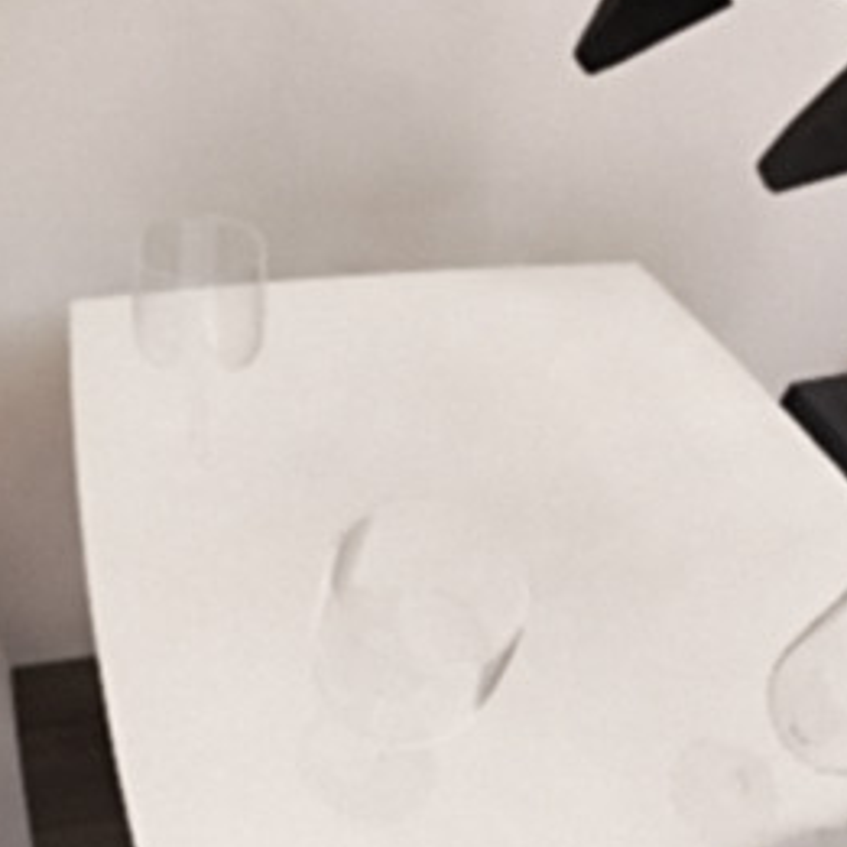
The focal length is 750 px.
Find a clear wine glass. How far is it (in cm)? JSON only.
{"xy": [429, 589], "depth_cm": 23.8}
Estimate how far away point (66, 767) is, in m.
0.854
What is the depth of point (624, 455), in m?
0.444
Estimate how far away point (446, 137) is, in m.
0.682
